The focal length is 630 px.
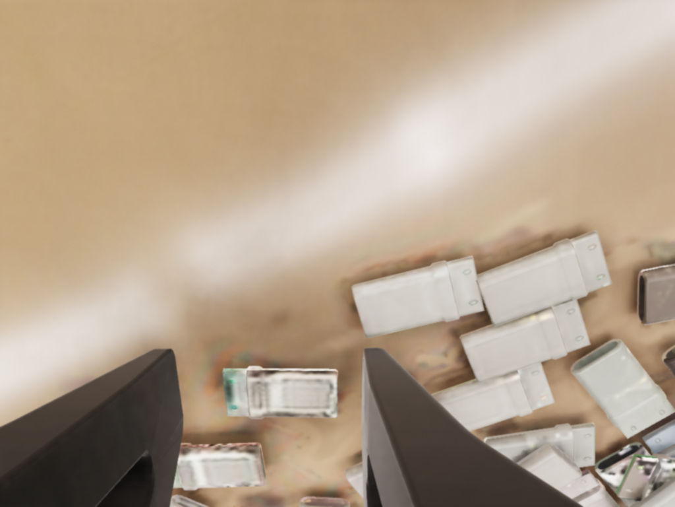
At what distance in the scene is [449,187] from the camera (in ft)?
0.267

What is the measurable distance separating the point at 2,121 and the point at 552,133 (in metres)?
0.069

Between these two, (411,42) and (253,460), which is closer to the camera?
(411,42)

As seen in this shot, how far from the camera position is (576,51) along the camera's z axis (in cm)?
7.4

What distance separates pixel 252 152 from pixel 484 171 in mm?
30

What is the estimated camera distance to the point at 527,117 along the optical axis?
3.05 inches

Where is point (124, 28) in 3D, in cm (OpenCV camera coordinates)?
(-2.5, -2.6, 7.4)

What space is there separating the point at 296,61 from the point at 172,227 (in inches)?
1.09

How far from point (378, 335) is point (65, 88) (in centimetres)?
5.1

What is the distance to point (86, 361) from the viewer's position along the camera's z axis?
0.310 ft

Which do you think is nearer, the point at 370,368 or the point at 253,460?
the point at 370,368

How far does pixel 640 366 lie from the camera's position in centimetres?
9.0

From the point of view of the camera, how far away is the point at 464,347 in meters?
0.088

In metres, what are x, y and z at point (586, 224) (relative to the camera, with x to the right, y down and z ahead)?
(0.033, -0.004, 0.084)

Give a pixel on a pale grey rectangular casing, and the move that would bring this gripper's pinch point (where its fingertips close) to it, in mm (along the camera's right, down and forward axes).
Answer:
(603,373), offset (48, -2, -1)

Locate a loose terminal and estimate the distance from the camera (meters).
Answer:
(270, 384), 0.090 meters

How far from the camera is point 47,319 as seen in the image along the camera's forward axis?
0.091 meters

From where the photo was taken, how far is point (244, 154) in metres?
0.080
